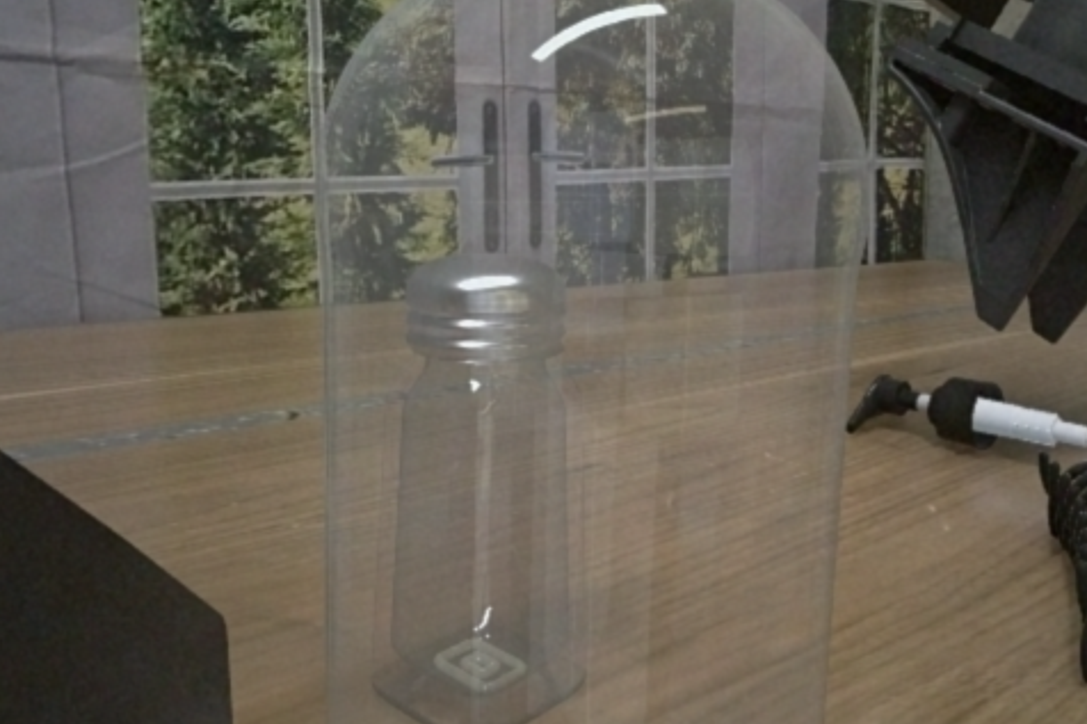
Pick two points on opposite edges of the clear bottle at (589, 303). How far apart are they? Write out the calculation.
Physical size ≈ 6.1 cm
Edge pixels: (321, 303), (855, 303)
Apparent size = 855 - 321 = 534 px
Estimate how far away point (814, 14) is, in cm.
106.6
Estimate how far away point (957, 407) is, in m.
0.415
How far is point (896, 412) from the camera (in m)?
0.447
